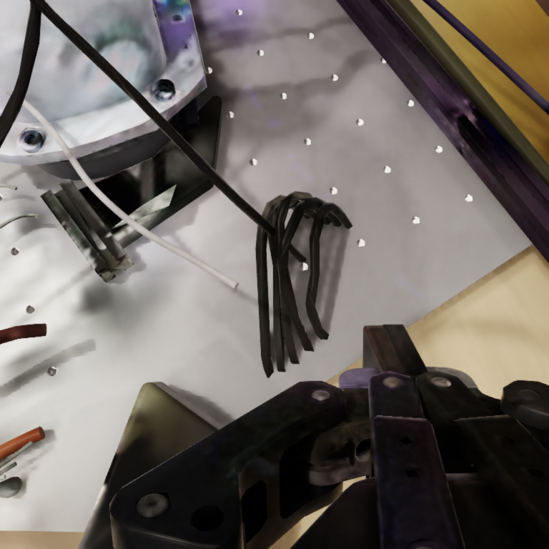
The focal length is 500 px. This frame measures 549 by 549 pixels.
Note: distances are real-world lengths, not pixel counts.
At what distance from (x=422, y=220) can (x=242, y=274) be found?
0.399 ft

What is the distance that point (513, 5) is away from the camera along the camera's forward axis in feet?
1.301

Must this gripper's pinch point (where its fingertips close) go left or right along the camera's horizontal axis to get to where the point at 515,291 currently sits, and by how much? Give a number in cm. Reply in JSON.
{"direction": "right", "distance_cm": 11.9}

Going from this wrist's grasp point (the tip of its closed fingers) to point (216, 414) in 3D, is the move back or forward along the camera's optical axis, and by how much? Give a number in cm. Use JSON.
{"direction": "forward", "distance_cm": 11.1}

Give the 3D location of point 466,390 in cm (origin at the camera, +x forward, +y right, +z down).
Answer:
(12.0, 4.6, 2.8)

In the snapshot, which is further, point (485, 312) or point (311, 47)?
point (311, 47)

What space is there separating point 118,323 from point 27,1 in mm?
171

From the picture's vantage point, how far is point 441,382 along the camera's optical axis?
123mm

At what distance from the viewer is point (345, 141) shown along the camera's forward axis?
1.113ft

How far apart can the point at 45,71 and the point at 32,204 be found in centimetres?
9.3

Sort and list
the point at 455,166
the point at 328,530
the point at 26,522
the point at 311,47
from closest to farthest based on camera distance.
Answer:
the point at 328,530 → the point at 26,522 → the point at 455,166 → the point at 311,47

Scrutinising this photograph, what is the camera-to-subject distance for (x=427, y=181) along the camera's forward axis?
33.1 centimetres

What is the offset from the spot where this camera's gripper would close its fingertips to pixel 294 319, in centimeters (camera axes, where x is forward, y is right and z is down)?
(10.3, -2.6, -0.2)

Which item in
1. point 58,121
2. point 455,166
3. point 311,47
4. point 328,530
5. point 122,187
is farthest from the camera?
point 311,47

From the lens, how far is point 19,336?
25.2cm

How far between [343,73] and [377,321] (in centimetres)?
18.1

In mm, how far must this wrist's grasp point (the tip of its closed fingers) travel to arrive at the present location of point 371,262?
148

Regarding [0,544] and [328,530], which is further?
[0,544]

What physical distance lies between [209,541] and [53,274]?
261mm

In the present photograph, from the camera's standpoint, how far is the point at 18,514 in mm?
263

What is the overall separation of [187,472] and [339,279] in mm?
225

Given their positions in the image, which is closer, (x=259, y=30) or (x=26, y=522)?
(x=26, y=522)

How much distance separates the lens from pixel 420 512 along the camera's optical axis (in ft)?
0.255

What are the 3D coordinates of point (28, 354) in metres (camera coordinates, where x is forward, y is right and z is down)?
(0.289, -0.142, 0.046)

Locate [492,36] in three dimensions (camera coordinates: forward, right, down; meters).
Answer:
(0.386, 0.169, -0.184)

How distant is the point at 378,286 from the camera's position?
0.308 meters

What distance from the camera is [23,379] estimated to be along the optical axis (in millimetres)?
285
